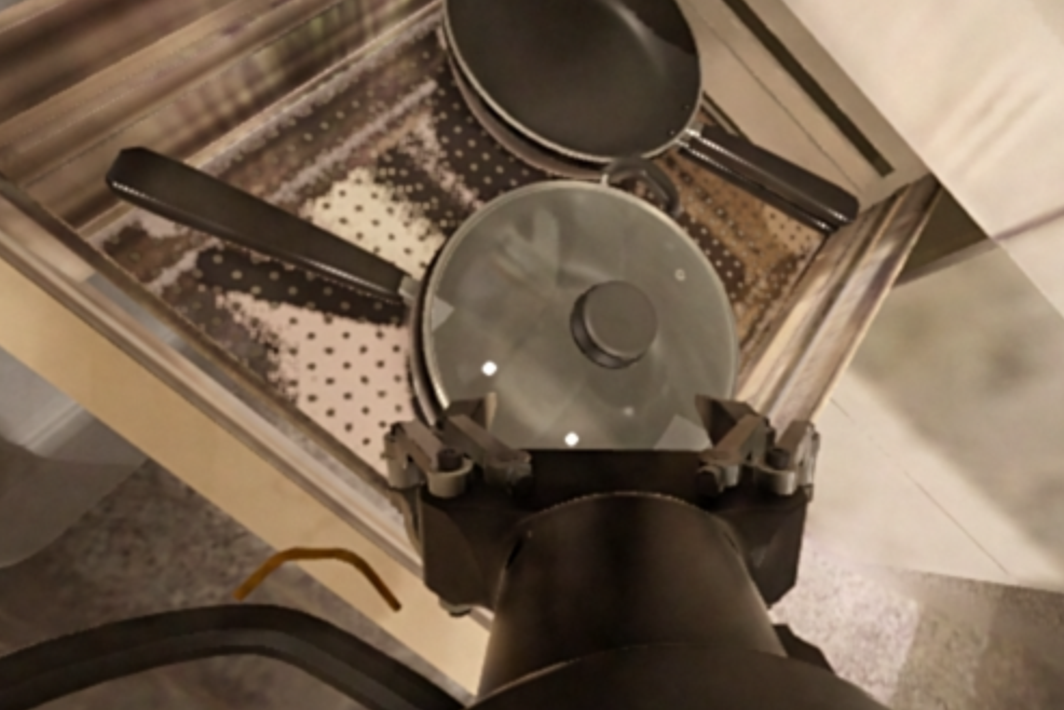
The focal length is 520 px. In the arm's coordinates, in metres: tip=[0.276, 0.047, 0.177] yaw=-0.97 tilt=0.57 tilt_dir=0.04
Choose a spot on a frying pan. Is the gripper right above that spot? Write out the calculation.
Frying pan: pixel (573, 171)
Where the gripper would land: (547, 417)
Error right in the picture ≈ 0.031 m
Error up in the picture ≈ 0.202 m
Picture right, in the arm's axes = (cos(yaw), sin(yaw)) = (cos(-0.97), sin(-0.97)) = (0.565, -0.825)
Picture up, in the arm's axes = (-sin(yaw), cos(yaw)) = (0.825, 0.565)
Move = error right × picture right + error up × picture up = 0.031 × (0.565, -0.825) + 0.202 × (0.825, 0.565) = (0.184, 0.089) m
Goal = tip + move = (0.276, 0.047) + (0.184, 0.089) = (0.460, 0.136) m
Distance to move = √(0.184² + 0.089²) = 0.204 m
Lined up (within 0.02 m)? 0.204 ≥ 0.02, so no
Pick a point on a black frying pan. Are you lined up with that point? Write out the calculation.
Black frying pan: pixel (551, 70)
Where the gripper would land: (547, 417)
Error right in the picture ≈ 0.016 m
Error up in the picture ≈ 0.297 m
Picture right, in the arm's axes = (cos(yaw), sin(yaw)) = (cos(-0.97), sin(-0.97)) = (0.565, -0.825)
Picture up, in the arm's axes = (-sin(yaw), cos(yaw)) = (0.825, 0.565)
Move = error right × picture right + error up × picture up = 0.016 × (0.565, -0.825) + 0.297 × (0.825, 0.565) = (0.254, 0.155) m
Goal = tip + move = (0.276, 0.047) + (0.254, 0.155) = (0.530, 0.202) m
Distance to move = √(0.254² + 0.155²) = 0.298 m
Lined up (within 0.02 m)? 0.298 ≥ 0.02, so no
